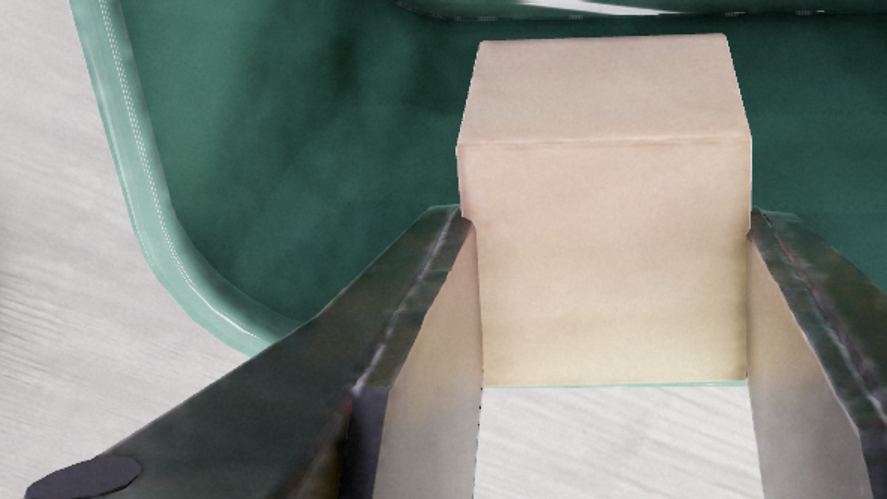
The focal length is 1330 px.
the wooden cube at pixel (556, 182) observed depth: 134 millimetres.
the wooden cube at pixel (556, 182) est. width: 29 millimetres.
